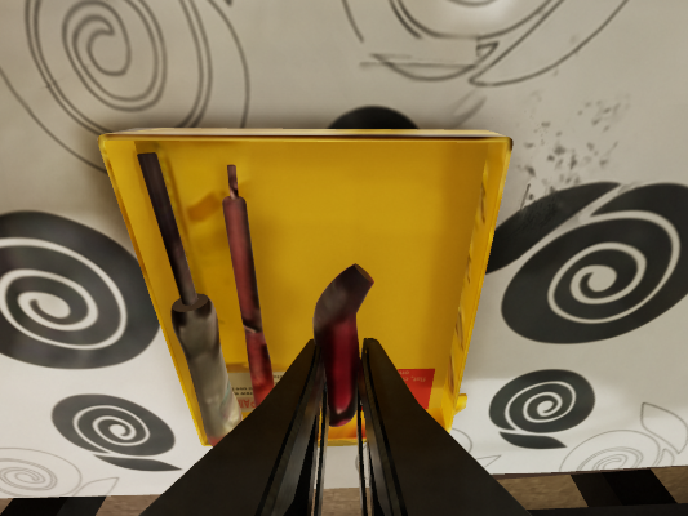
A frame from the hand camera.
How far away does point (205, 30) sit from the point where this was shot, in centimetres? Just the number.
8.2
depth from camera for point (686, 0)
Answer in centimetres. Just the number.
7.5
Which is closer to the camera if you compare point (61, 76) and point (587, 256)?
point (61, 76)
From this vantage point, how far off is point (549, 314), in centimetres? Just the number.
12.2
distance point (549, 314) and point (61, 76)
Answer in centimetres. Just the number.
17.3
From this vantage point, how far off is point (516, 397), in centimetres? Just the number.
14.5
